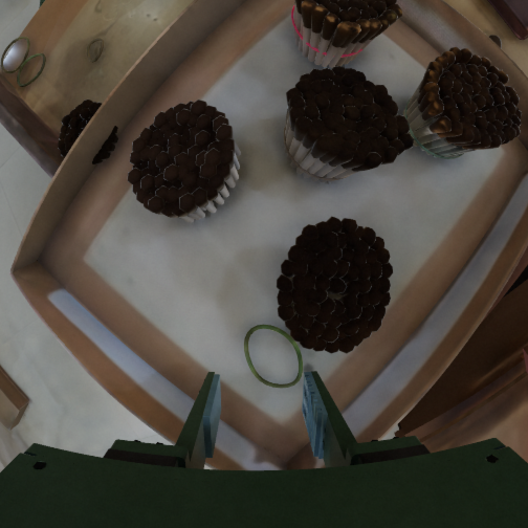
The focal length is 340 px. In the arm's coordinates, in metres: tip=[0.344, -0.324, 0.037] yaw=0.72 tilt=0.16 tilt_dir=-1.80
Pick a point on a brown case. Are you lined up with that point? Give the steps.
Brown case: pixel (524, 4)
Where the gripper would land: (269, 359)
Error right in the picture ~ 0.209 m
Error up in the picture ~ 0.281 m
Picture right, in the arm's axes = (cos(yaw), sin(yaw)) = (cos(0.72), sin(0.72)) = (0.752, 0.659)
Picture up, in the arm's axes = (-sin(yaw), cos(yaw)) = (-0.659, 0.752)
Move = error right * picture right + error up * picture up = 0.209 * (0.752, 0.659) + 0.281 * (-0.659, 0.752) = (-0.028, 0.349) m
Goal = tip + move = (0.344, -0.324) + (-0.028, 0.349) = (0.316, 0.025) m
Length of the move = sqrt((-0.028)**2 + 0.349**2) = 0.350 m
Lined up (within 0.02 m)? 0.350 >= 0.02, so no
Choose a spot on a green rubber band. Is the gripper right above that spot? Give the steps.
Green rubber band: pixel (301, 366)
Where the gripper would land: (269, 359)
Error right in the picture ~ 0.021 m
Error up in the picture ~ -0.004 m
Picture right, in the arm's axes = (cos(yaw), sin(yaw)) = (cos(0.72), sin(0.72)) = (0.752, 0.659)
Picture up, in the arm's axes = (-sin(yaw), cos(yaw)) = (-0.659, 0.752)
Move = error right * picture right + error up * picture up = 0.021 * (0.752, 0.659) + (-0.004) * (-0.659, 0.752) = (0.018, 0.011) m
Goal = tip + move = (0.344, -0.324) + (0.018, 0.011) = (0.362, -0.313) m
Length of the move = sqrt(0.018**2 + 0.011**2) = 0.021 m
Lined up (within 0.02 m)? 0.021 >= 0.02, so no
